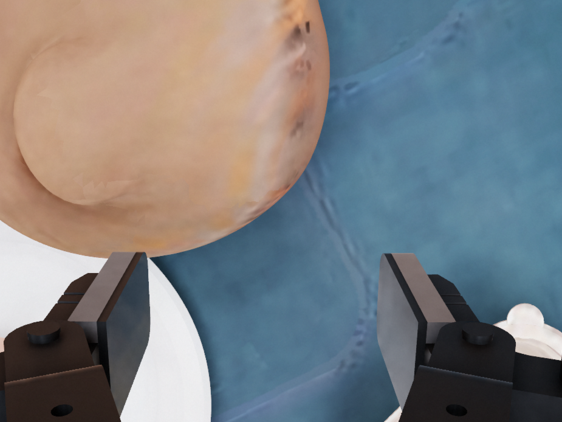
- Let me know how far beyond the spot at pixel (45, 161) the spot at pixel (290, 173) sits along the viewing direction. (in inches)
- roughly 2.4 inches
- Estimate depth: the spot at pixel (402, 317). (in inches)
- roughly 5.1 inches
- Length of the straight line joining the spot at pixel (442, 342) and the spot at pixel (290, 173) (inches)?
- roughly 5.8 inches
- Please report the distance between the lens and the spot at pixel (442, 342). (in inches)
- roughly 4.2 inches
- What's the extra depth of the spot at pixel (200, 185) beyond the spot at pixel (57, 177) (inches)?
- roughly 1.2 inches
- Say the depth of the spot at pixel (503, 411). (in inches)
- roughly 3.2 inches
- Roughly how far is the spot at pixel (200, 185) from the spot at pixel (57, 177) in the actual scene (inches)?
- roughly 1.9 inches
